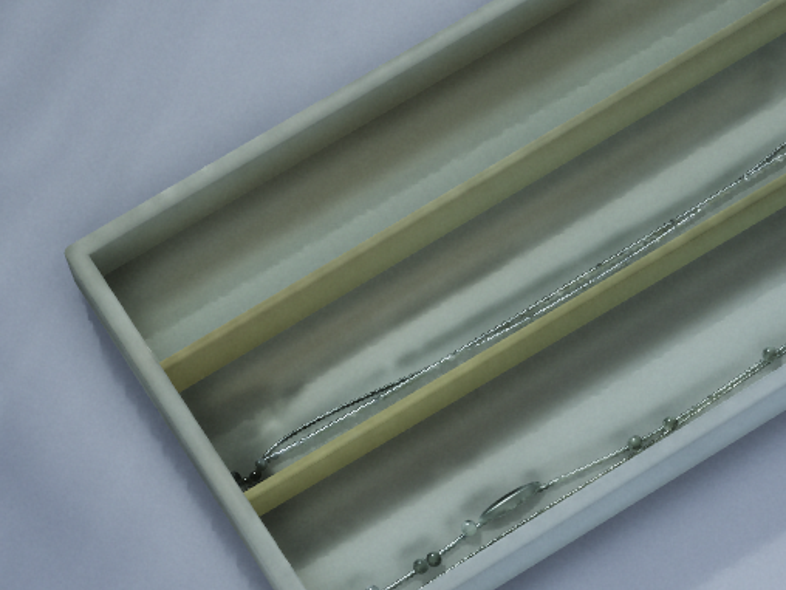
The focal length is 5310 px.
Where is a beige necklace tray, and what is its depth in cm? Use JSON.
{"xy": [189, 279], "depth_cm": 142.4}
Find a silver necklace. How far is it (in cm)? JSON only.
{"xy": [259, 468], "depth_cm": 140.5}
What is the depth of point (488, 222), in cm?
143.1
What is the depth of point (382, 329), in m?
1.422
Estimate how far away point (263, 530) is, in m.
1.382
